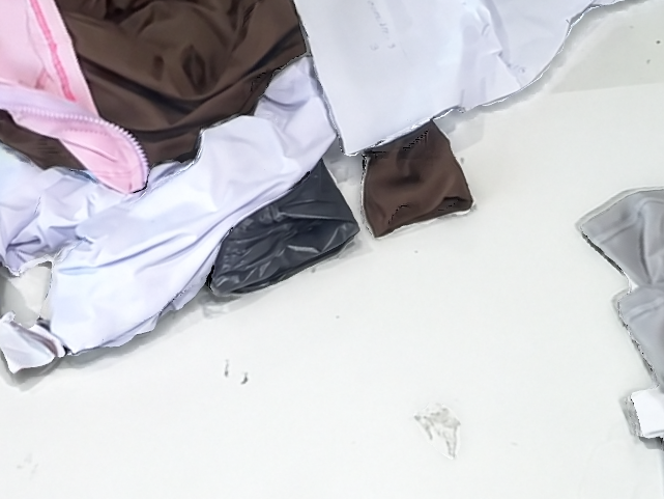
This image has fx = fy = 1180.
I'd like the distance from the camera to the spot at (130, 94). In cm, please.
roughly 82.2 centimeters
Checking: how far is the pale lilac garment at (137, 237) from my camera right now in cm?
roughly 75.7 centimeters
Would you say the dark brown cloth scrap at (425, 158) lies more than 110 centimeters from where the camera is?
no
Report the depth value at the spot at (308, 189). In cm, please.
roughly 78.5 centimeters
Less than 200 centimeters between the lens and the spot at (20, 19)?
yes
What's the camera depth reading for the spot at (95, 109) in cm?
roughly 82.8 centimeters
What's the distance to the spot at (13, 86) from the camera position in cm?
roughly 83.1 centimeters
